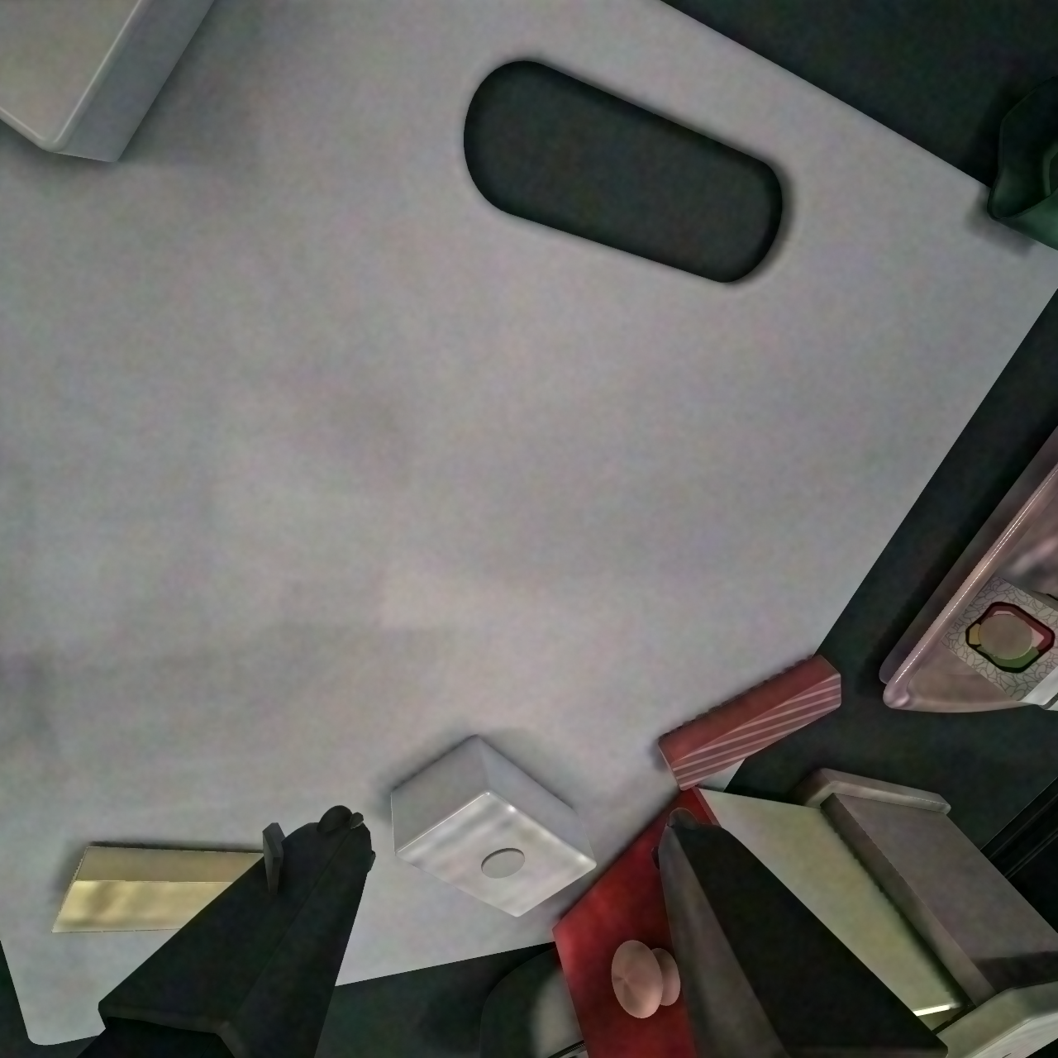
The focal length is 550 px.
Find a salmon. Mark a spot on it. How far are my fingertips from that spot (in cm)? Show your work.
Where the fingertips would meet: pixel (513, 833), depth ≈ 8.3 cm
Salmon: pixel (801, 696), depth ≈ 21.3 cm
Ahead = object depth − fingertip depth = 21.3 − 8.3 = 13.0 cm
Right of the fingertips ≈ 10.9 cm
Down from the fingertips ≈ 1.9 cm
Distance = √(ahead² + right² + down²) = √(13.0² + 10.9² + 1.9²) = 17.1 cm
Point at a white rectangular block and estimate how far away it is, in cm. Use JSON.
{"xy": [516, 848], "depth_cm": 18.9}
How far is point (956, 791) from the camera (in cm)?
37.0
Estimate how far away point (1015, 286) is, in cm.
15.5
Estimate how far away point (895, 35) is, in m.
0.120
